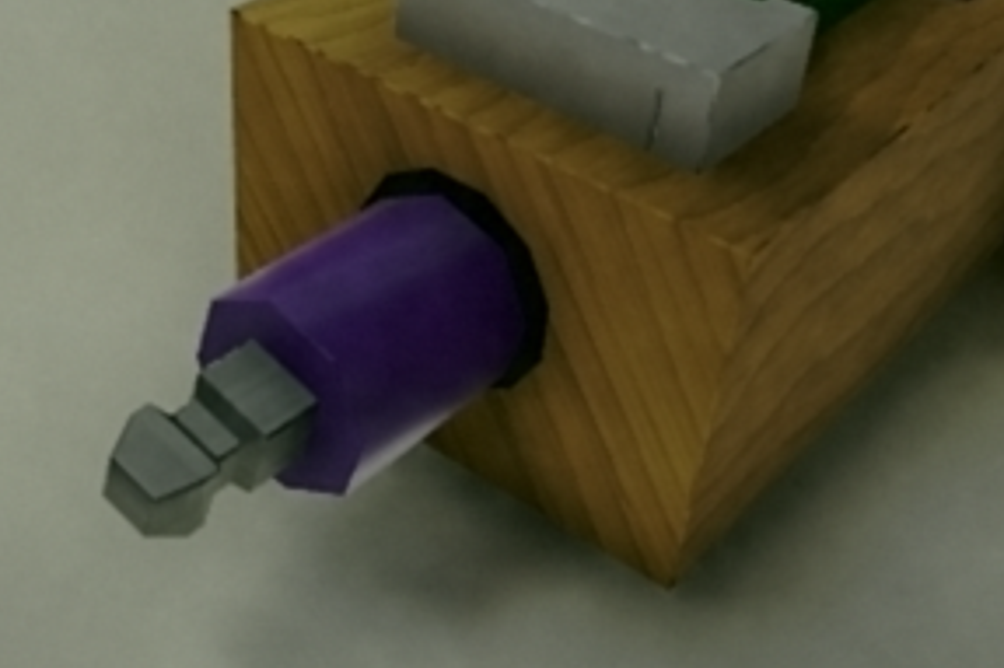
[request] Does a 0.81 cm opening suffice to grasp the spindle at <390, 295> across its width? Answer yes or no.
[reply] No
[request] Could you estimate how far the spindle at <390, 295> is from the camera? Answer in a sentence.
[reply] The spindle at <390, 295> sits 11.8 cm from the camera.
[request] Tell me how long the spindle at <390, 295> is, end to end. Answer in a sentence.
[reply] The actual length of the spindle at <390, 295> is close to 3.9 cm.
